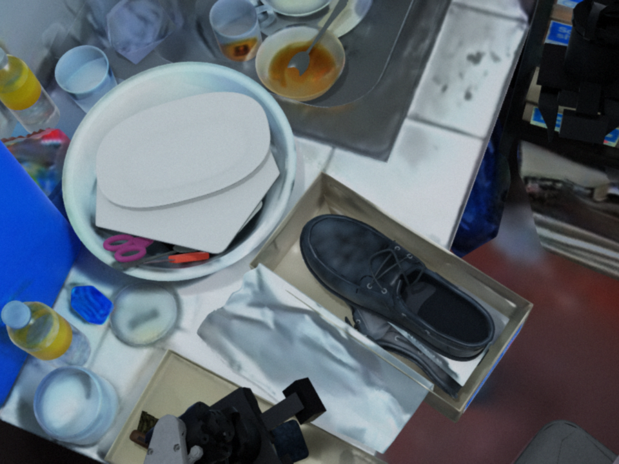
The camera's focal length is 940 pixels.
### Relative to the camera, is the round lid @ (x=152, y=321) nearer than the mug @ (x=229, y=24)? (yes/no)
Yes.

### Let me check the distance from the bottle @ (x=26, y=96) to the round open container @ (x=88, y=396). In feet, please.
1.4

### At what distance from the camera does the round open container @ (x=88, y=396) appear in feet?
3.9

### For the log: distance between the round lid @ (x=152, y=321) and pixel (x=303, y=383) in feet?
1.1

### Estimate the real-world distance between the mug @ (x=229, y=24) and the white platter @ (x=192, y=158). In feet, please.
1.4

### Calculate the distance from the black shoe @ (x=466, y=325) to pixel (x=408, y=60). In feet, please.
1.4

